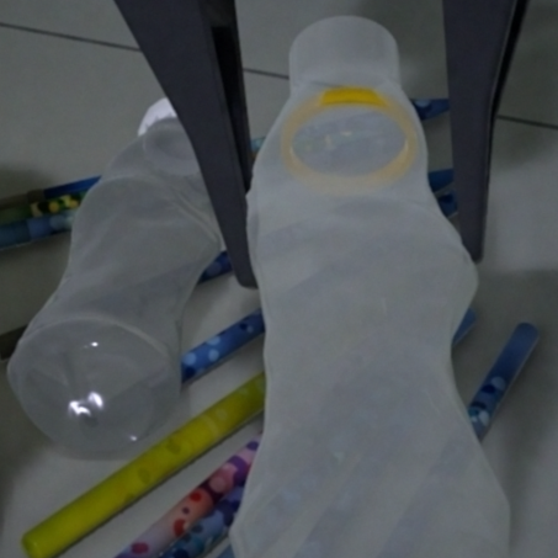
**Question:** Give me the difference in range between the surface at column 216, row 525 and the surface at column 201, row 58, the first being farther.
**Answer:** 19.0 cm

**Question:** Give me the difference in range between the surface at column 159, row 476 and the surface at column 483, row 229, the first being farther.
**Answer:** 20.2 cm

**Question:** Give me the difference in range between the surface at column 222, row 359 and the surface at column 138, row 28, the first being farther.
**Answer:** 26.4 cm

